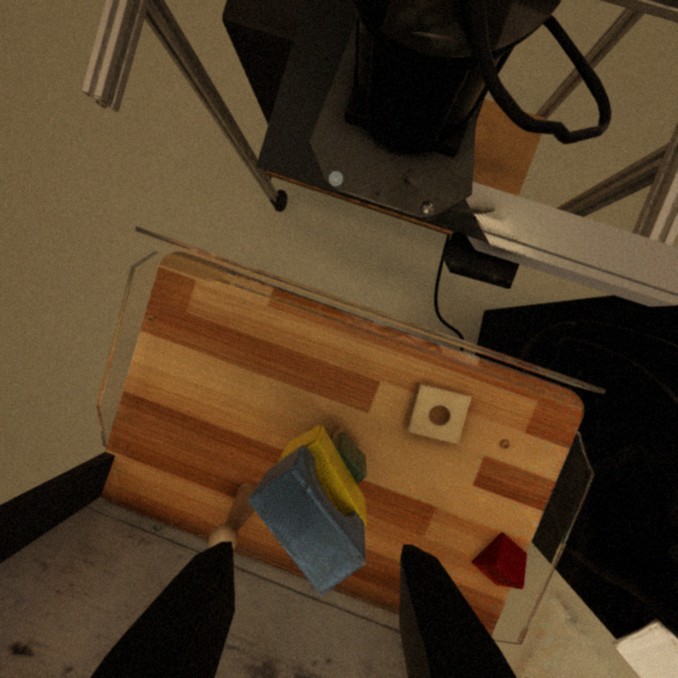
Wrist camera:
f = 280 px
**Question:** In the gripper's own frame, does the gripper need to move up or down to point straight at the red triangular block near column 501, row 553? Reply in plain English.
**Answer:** In the gripper's own frame, pointing straight at the red triangular block near column 501, row 553 requires the gripper to move down.

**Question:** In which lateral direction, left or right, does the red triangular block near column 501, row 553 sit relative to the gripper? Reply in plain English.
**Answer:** To bring the tool in line with the red triangular block near column 501, row 553, nudge it right.

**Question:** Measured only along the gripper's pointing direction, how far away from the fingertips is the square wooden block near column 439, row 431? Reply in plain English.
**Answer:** For the fingertips to be even with the square wooden block near column 439, row 431, the arm must advance 14.5 centimeters.

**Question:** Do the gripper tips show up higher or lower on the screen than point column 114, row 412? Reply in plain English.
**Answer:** The gripper tips are lower in the picture.

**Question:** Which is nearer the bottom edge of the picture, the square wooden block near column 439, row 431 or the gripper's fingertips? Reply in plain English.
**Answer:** The gripper's fingertips are closer to the bottom edge than the square wooden block near column 439, row 431.

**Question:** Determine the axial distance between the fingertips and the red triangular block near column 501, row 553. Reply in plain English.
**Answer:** Measured along the approach axis, the fingertips are short of the red triangular block near column 501, row 553 by 13.8 centimeters.

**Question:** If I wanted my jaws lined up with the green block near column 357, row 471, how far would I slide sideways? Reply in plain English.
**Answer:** The sideways correction needed to align the end effector with the green block near column 357, row 471 is 2.0 centimeters to the right.

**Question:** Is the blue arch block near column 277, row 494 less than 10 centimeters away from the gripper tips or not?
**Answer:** yep

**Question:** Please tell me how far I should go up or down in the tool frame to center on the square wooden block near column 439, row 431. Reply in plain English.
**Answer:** For the arm to point straight at the square wooden block near column 439, row 431, its up/down shift in the gripper's frame is 1.3 centimeters down.

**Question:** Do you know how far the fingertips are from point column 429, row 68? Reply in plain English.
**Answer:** The distance separating point column 429, row 68 from the fingertips is 21.6 centimeters.

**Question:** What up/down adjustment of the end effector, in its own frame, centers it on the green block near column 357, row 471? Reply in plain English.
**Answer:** The TCP, moving up or down in the gripper's own frame to center on the green block near column 357, row 471, needs to go 2.5 centimeters down.

